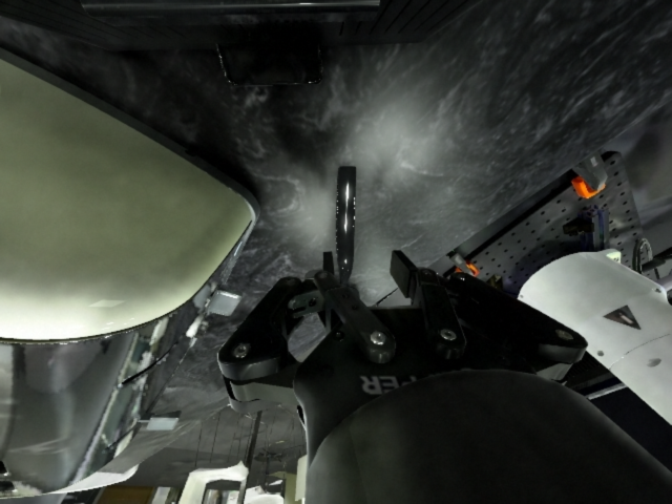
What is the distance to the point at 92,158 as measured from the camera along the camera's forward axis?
11.9cm

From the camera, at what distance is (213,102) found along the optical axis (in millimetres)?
175

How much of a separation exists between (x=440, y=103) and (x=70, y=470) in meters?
0.425

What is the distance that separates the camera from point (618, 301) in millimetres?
296

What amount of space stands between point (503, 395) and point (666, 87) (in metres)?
0.371

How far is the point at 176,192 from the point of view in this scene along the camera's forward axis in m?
0.142

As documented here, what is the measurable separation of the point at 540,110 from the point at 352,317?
10.74 inches

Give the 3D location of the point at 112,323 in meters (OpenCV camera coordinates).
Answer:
(-0.091, 0.029, 0.086)

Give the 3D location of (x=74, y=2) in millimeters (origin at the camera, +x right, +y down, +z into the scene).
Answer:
(-114, -108, 91)

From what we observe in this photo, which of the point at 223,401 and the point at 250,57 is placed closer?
the point at 250,57

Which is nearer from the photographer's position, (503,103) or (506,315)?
(506,315)

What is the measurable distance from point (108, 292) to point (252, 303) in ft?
0.773

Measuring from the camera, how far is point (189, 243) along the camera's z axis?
123 mm

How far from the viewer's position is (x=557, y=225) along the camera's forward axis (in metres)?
0.367

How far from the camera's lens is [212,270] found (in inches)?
5.27

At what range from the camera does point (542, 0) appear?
0.157 metres

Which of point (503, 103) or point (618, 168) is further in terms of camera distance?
point (618, 168)
